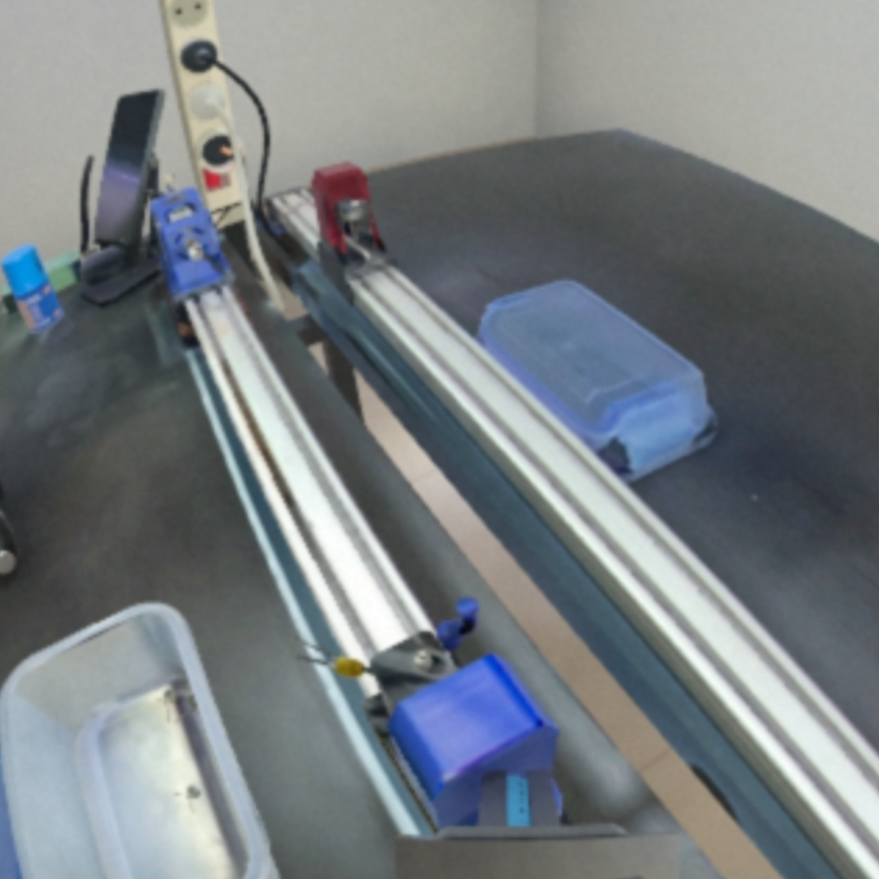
Query: Need the left-right offset of the translucent tub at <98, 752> wrt the fingertips. In mm, please.
Result: Left by 191 millimetres
Query: which way to nudge the arm for the surface at <93, 641>, left or right
Result: Left
Query: Work out how far the translucent tub is from the camera's viewpoint. In mm, please.
Result: 250 millimetres
Query: how far till the fingertips are even with the surface at <93, 641>
In mm, please.
Result: 86 millimetres
Query: For the surface at <93, 641>, give the up-or-down offset from the gripper's boresight in the wrist image. In mm, please.
Result: Up by 12 millimetres
